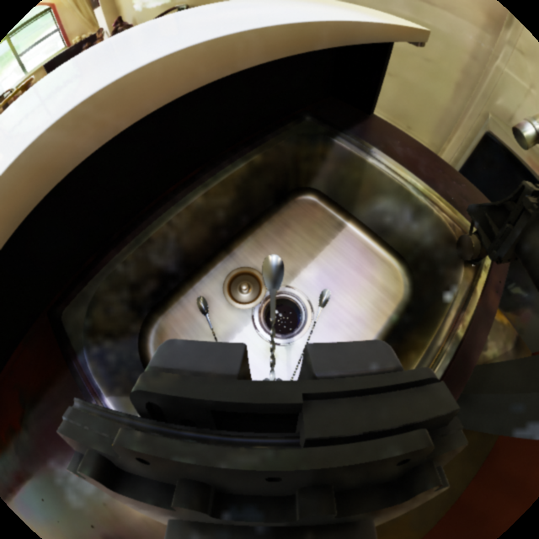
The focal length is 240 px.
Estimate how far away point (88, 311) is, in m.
0.272
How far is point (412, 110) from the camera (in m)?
1.147
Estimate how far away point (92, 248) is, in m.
0.295
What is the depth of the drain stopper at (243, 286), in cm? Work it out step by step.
True size ≈ 8.1 cm
Endpoints: (238, 267), (249, 308)
Size in the image = √((249 − 238)² + (308 − 267)²) = 42 px
Depth = focal length × true size / size in the image = 240 × 8.1 / 42 = 46.3 cm
